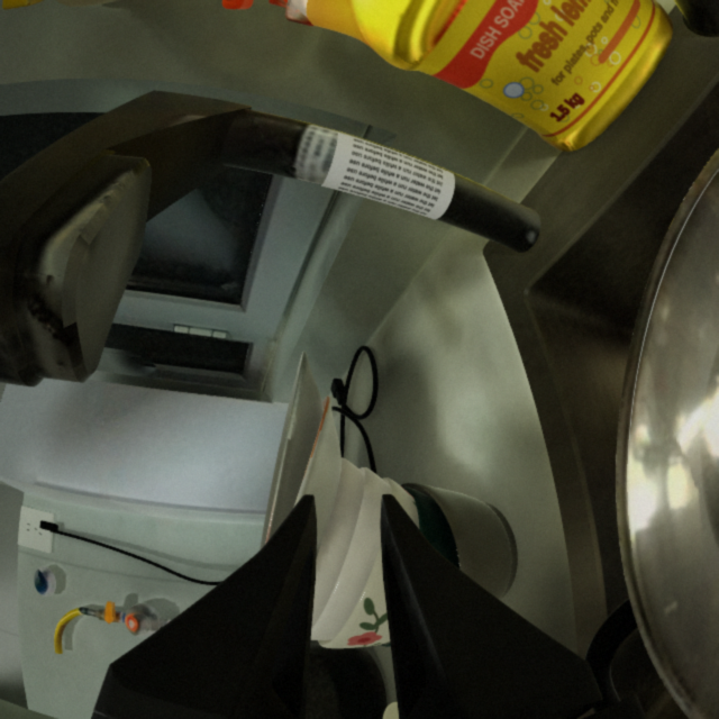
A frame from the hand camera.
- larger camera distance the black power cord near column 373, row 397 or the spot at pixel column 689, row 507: black power cord near column 373, row 397
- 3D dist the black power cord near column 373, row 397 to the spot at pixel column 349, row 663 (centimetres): 35.4
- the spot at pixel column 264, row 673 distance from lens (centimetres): 3.8
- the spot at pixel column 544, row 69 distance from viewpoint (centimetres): 14.0
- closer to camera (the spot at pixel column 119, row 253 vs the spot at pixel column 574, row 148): spot at pixel column 119, row 253
